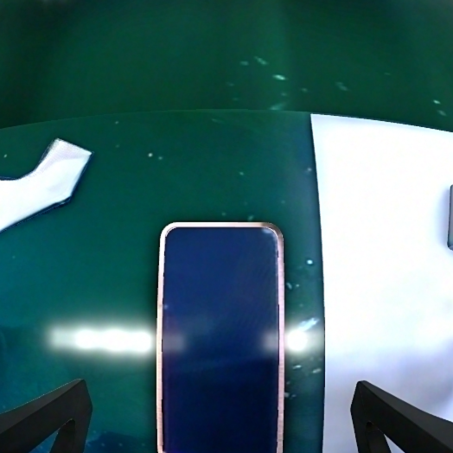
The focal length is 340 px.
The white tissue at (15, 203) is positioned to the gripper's left.
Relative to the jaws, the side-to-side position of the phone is 0.006 meters to the left.
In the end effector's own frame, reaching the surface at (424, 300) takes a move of 0.142 meters to the right, 0.020 meters down and 0.107 meters forward.
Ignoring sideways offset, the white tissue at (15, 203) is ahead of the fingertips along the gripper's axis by 0.145 meters.
